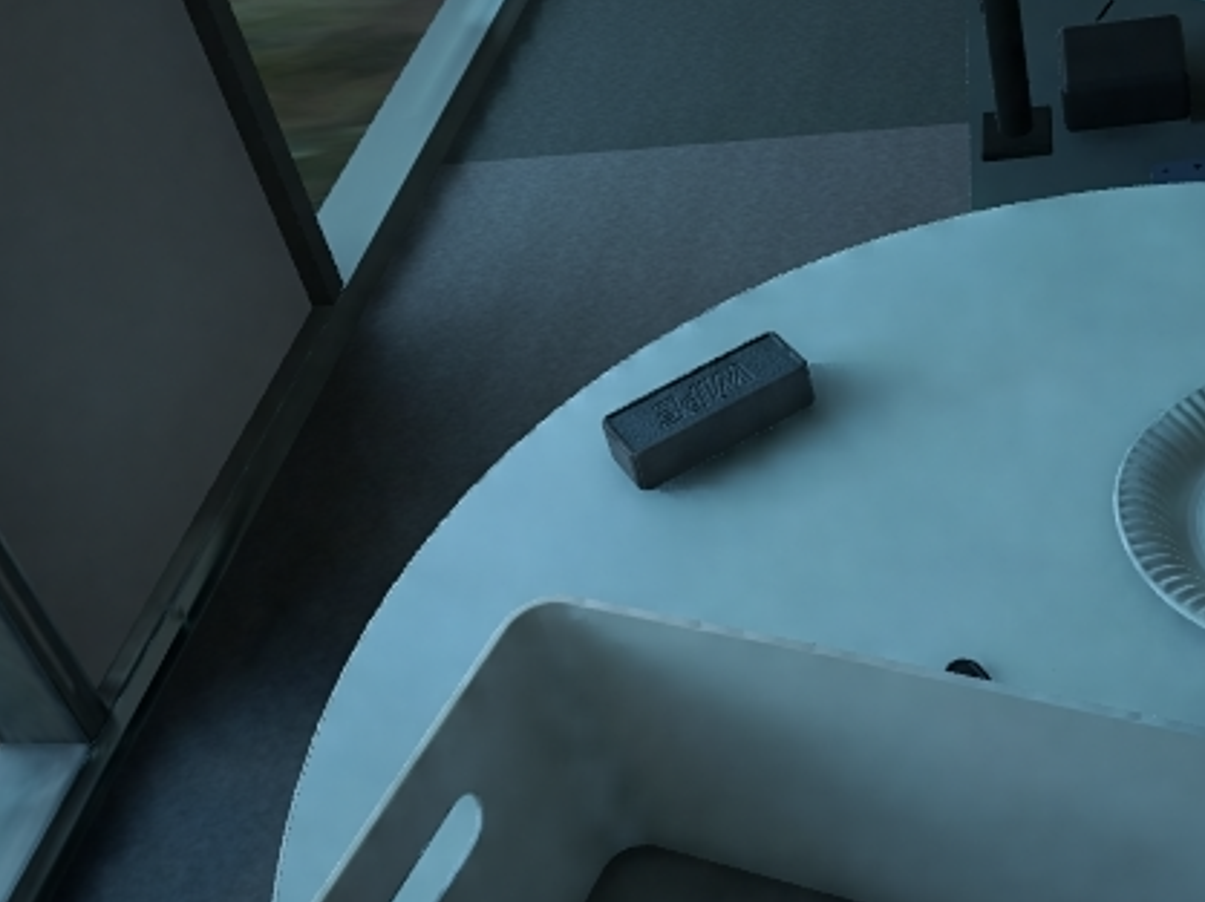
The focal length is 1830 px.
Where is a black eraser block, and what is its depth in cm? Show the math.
Pixel: (632, 430)
Edge pixels: (614, 460), (803, 360)
Apparent size = sqrt((803 - 614)^2 + (460 - 360)^2) = 214 px
Physical size ≈ 13.0 cm
Depth = focal length * physical size / apparent size = 1830 * 13.0 / 214 = 111.2 cm
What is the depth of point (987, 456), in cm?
106.0
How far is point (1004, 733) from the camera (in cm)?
72.9
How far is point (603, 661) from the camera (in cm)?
82.0
